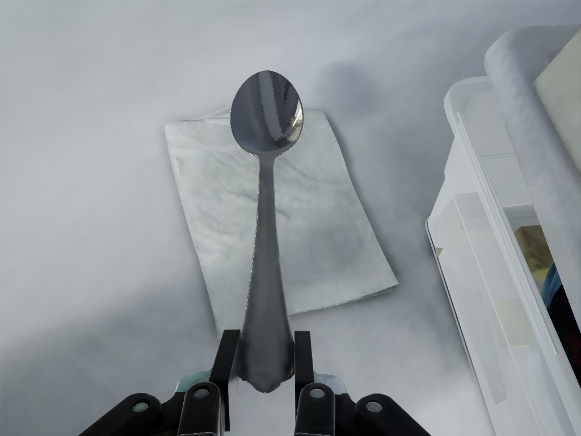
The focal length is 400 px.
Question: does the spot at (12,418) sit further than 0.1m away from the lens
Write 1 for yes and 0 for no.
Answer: 1

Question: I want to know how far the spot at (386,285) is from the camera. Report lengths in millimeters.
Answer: 265mm.

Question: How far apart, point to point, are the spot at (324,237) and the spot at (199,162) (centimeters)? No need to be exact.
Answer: 11cm.

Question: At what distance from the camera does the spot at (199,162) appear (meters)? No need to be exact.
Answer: 0.31m.

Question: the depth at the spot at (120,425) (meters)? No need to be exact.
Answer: 0.12m.

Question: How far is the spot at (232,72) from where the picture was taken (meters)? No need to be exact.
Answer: 0.37m.

